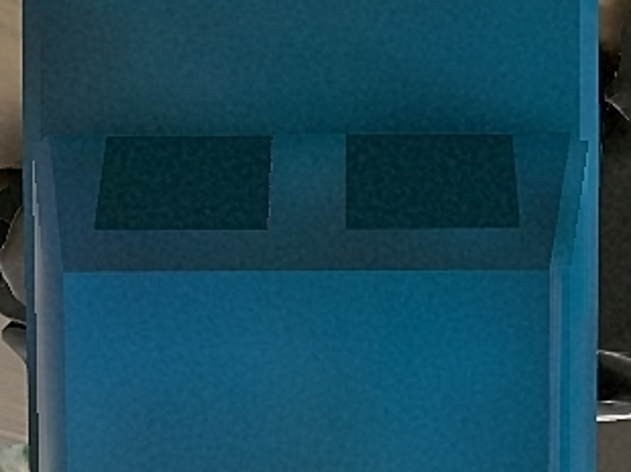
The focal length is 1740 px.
From where this photo was taken, how far away is the blue toy car located at <377, 45>, in mm? 96
What's the camera's distance to the surface at <208, 363>, in mm? 89
depth from camera for the surface at <47, 15>
[mm] 97
Tell me the distance from the viewpoint to the surface at <253, 212>. [mm] 91
Determine whether the surface at <322, 369> is positioned at a distance of less than 54 mm from the camera. True or false? False.
distance from camera to the surface at <593, 29>, in mm? 97
Camera-to-surface at <520, 66> range, in mm? 96
So how far away from us is the surface at <420, 310> in this picture, in mm? 88
